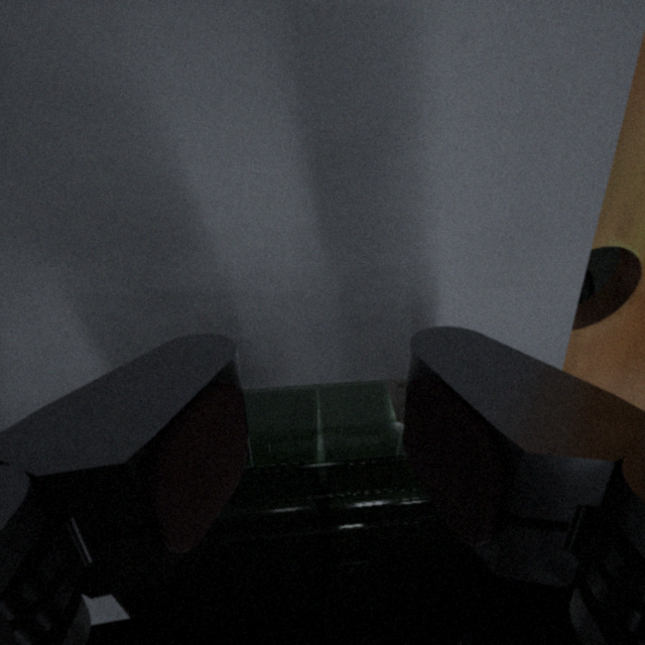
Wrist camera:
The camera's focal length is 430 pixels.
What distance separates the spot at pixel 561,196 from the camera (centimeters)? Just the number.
15.5

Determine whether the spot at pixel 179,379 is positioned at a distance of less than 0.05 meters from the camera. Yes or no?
No.

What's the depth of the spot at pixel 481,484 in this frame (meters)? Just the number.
0.081

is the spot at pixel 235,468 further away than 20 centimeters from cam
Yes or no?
No.

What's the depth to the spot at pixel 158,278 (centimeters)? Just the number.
16.2

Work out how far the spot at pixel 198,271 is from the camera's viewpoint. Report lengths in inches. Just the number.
6.4

